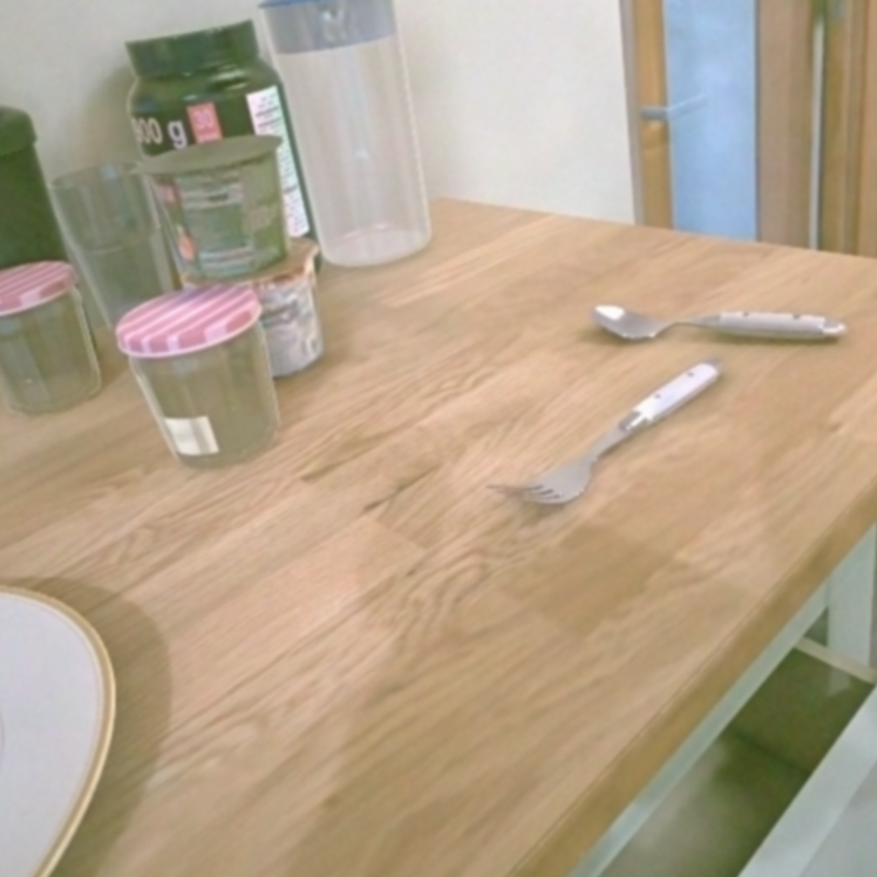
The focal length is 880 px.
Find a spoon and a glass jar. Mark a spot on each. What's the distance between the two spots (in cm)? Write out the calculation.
Spoon: pixel (768, 323), depth ≈ 57.9 cm
Glass jar: pixel (206, 396), depth ≈ 51.0 cm
Gap in the image plane ≈ 35.0 cm
Depth gap = 57.9 - 51.0 = 6.9 cm
Total distance = √(gap in the image plane² + depth gap²) = √(35.0² + 6.9²) = 35.7 cm
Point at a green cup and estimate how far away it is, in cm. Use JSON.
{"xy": [227, 185], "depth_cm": 57.1}
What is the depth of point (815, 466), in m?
0.45
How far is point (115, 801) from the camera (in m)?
0.33
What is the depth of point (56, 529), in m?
0.51
